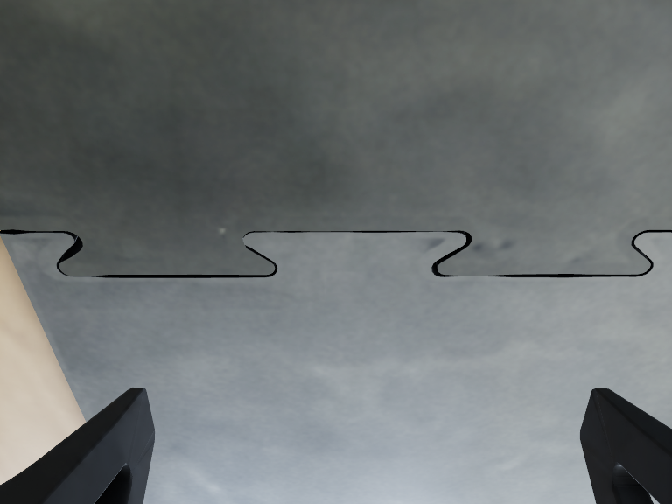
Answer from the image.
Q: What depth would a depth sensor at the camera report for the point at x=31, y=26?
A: 14.3 cm.
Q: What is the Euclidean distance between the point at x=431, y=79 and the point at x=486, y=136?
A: About 2.3 cm, straight-line.
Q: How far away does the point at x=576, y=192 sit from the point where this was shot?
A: The point at x=576, y=192 sits about 17.5 cm away.
